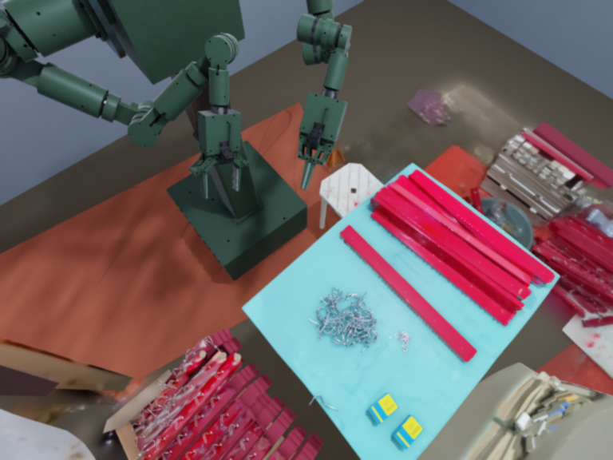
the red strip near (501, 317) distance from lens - 86.4 cm
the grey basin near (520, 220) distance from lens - 199.4 cm
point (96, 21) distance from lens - 71.1 cm
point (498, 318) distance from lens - 86.6 cm
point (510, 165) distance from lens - 196.3 cm
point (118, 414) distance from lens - 106.6 cm
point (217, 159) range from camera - 81.8 cm
